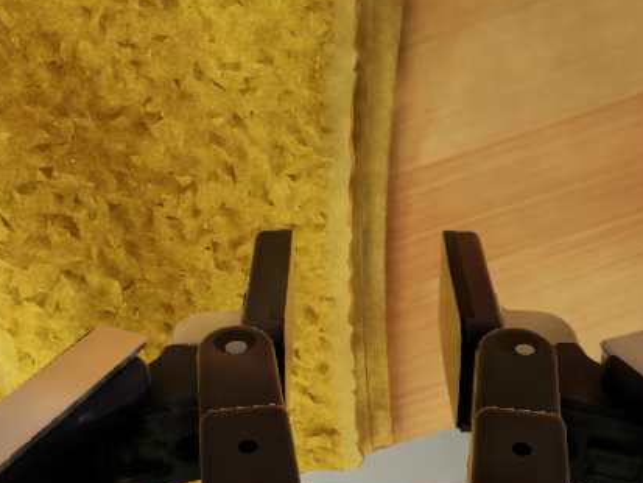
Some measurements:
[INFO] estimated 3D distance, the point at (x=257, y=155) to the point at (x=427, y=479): 81 cm.
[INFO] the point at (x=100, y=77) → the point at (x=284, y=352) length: 9 cm.
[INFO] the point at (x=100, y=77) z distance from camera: 21 cm.
